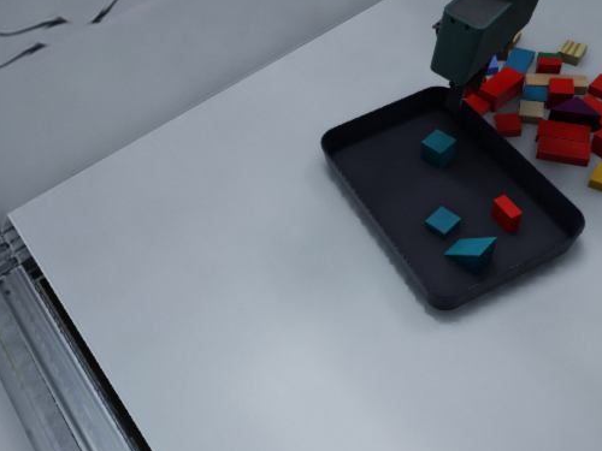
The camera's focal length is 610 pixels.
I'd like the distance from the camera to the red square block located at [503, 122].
765 mm
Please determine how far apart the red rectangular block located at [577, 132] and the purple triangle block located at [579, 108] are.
30 mm
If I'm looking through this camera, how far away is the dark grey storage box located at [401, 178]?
744 mm
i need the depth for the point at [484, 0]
595 mm
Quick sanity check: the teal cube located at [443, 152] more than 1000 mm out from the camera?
no
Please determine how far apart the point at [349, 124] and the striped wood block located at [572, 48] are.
337 mm
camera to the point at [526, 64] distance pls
826 mm
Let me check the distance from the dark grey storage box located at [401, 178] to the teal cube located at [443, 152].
59 mm
